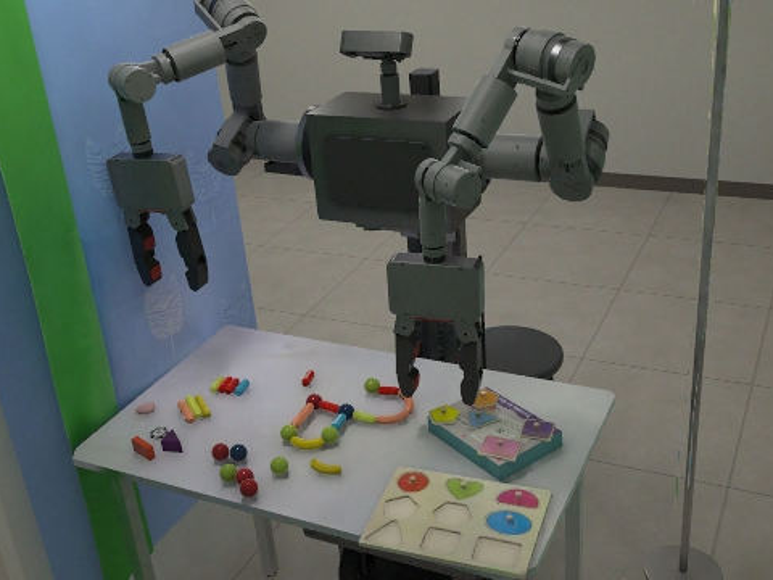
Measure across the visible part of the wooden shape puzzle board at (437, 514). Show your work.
True size ≈ 29.7 cm
Opposite edges: (378, 502), (539, 535)
Size in the image = √((539 − 378)² + (535 − 502)²) = 164 px
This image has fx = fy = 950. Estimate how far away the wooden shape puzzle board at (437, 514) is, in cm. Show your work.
Distance = focal length × true size / size in the image = 950 × 29.7 / 164 = 172.0 cm
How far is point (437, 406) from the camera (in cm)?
201.5
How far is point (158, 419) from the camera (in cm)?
205.8
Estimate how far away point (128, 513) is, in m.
2.034
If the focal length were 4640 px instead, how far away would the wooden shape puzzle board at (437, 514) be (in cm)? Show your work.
Distance = focal length × true size / size in the image = 4640 × 29.7 / 164 = 840.3 cm
